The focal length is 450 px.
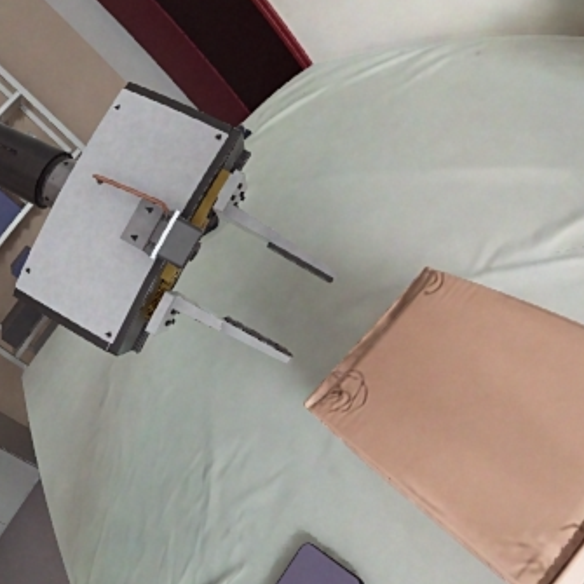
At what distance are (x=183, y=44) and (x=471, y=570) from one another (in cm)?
188.4

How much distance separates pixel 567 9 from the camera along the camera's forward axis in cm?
62.2

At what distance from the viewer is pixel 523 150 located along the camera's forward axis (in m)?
0.516

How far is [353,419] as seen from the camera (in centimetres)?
27.5

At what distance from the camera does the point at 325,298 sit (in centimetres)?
53.4

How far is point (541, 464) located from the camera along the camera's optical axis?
18.9 centimetres

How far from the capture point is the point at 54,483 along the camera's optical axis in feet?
2.014

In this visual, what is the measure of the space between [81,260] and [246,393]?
0.979 feet

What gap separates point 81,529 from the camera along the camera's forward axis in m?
0.506

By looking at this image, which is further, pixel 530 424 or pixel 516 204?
pixel 516 204

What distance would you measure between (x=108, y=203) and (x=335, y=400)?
7.57 inches

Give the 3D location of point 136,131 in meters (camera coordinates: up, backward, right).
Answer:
(0.100, -0.251, -0.091)

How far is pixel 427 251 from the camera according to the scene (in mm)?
491

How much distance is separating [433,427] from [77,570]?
50.9 centimetres

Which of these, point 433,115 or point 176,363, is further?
point 433,115

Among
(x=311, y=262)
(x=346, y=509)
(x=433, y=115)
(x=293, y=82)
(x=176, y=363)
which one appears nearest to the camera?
(x=311, y=262)

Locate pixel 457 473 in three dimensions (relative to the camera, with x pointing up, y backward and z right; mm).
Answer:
(-93, -212, 89)

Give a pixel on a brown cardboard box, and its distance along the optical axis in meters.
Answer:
[532,466], 0.191 meters
